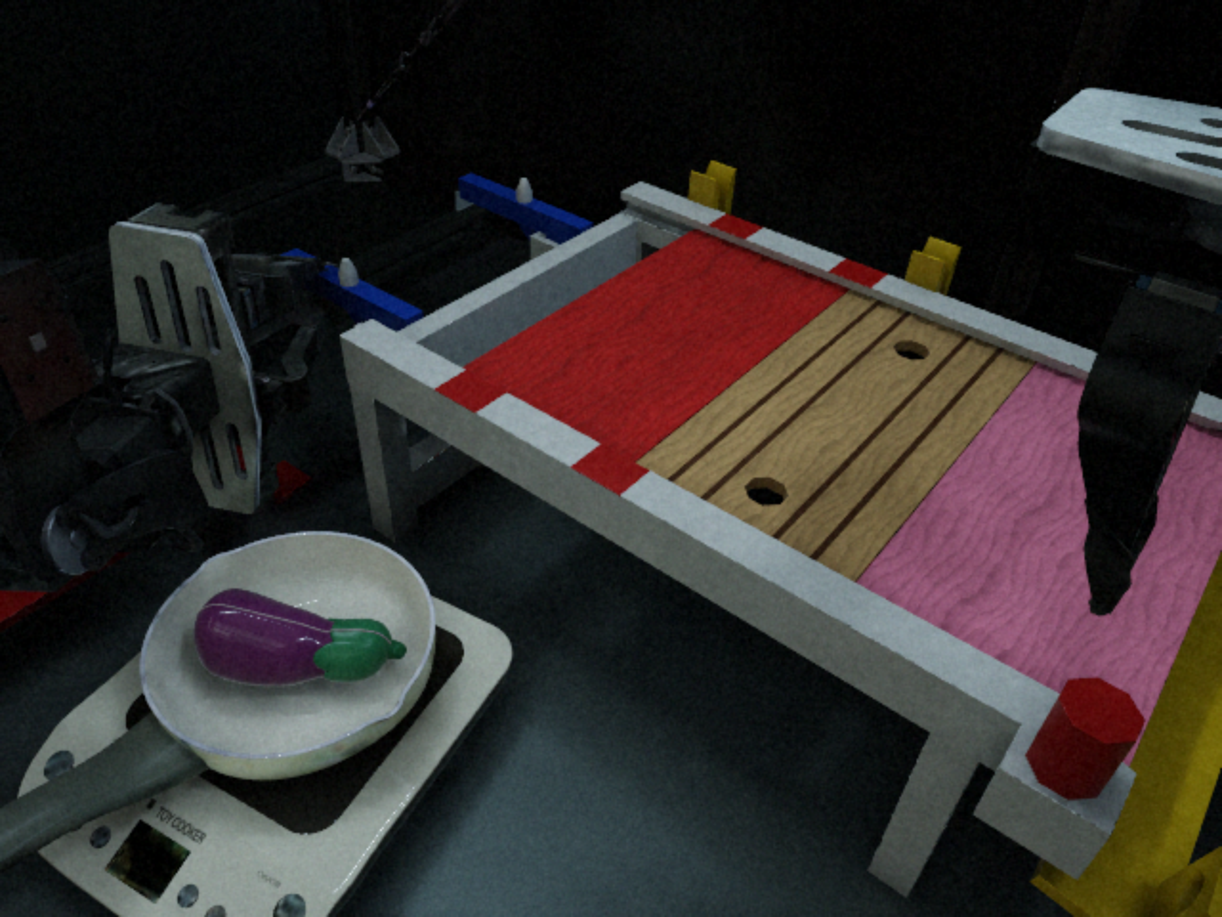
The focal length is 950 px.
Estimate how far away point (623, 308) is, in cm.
50.0
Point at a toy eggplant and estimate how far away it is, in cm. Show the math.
Position in the image: (358, 652)
Endpoints: (195, 625), (380, 668)
Size in pixels = sqrt((380 - 195)**2 + (668 - 625)**2) = 190 px
True size ~ 7.7 cm
Depth = focal length * true size / size in pixels = 950 * 7.7 / 190 = 38.5 cm
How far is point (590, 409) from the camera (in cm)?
43.2
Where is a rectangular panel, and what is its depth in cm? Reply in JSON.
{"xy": [688, 352], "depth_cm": 47.1}
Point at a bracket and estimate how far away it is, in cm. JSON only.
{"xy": [566, 230], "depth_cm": 58.6}
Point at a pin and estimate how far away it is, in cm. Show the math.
Position in the image: (1087, 707)
Endpoints: (1054, 792), (1115, 688)
Size in pixels = sqrt((1115 - 1054)**2 + (792 - 688)**2) = 121 px
True size ~ 3.6 cm
Depth = focal length * true size / size in pixels = 950 * 3.6 / 121 = 28.3 cm
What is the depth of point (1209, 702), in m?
0.365
